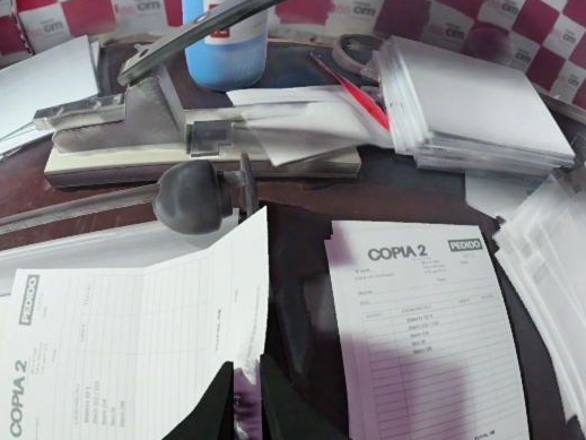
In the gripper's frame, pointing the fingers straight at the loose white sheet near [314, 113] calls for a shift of 0.061 metres to the right and 0.076 metres up.
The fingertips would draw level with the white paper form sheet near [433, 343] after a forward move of 0.078 metres.
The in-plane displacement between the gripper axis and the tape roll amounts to 0.168 metres to the right and 0.174 metres up.
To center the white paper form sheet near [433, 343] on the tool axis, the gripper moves 0.127 metres to the right and 0.061 metres down.
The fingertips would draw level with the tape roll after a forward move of 0.356 metres.
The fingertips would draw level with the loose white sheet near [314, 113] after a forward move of 0.216 metres.
